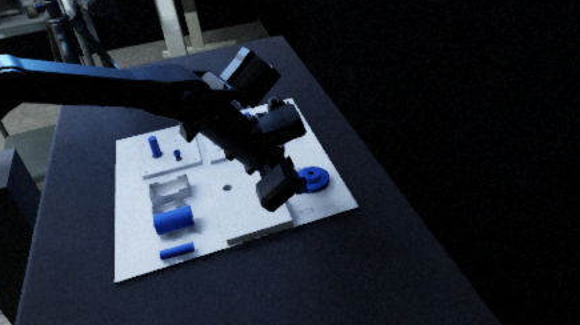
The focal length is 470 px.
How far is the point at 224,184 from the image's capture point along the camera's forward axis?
82.5 centimetres

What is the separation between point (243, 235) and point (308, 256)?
106mm

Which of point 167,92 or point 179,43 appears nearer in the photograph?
point 167,92

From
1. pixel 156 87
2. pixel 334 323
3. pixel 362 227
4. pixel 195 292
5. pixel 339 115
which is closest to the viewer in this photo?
pixel 156 87

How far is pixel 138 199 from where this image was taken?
0.843 m

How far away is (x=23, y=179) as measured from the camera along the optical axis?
1031 millimetres

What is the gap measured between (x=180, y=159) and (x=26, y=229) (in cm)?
36.8

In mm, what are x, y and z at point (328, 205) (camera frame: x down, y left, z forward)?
(71, -65, 773)

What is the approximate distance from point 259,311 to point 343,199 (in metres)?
0.235

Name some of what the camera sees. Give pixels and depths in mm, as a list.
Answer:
- large blue cylinder (168,225): 750 mm

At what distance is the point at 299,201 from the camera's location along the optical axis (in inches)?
31.05

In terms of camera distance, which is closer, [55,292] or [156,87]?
[156,87]

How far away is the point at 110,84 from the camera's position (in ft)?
1.695

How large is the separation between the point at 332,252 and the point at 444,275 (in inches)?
6.44

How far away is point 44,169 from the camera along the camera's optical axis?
2.080 metres

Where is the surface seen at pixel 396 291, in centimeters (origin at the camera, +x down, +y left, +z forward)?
(17.5, -14.6, 63.8)

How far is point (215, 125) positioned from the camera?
0.614 m

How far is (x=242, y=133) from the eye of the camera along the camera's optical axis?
63.7cm
